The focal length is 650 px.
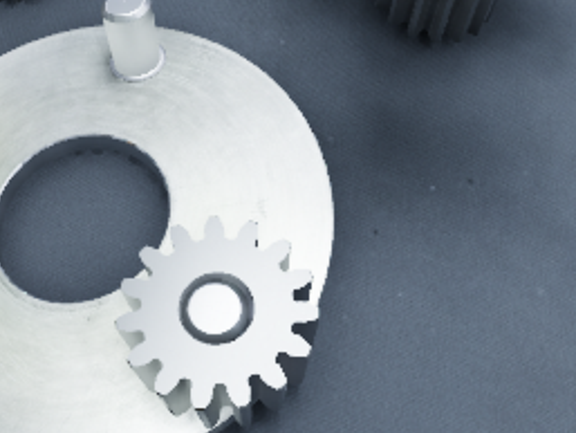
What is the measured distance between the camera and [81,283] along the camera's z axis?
169 mm

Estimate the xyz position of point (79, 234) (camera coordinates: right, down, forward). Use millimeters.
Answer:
(-58, 4, 176)

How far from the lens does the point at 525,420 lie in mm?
156

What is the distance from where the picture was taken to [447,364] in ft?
0.533

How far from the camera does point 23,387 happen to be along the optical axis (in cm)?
14.8

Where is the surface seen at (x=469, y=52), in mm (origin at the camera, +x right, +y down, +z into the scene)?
(61, -57, 212)

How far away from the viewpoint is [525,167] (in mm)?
192

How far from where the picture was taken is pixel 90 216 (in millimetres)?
178

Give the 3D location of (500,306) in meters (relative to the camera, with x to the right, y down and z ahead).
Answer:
(0.058, 0.024, 0.170)

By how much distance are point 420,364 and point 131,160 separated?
0.100 m

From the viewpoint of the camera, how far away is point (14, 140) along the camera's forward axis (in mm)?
180

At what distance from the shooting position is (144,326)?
129mm

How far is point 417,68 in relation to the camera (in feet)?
0.679

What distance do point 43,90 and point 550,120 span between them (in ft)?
0.524
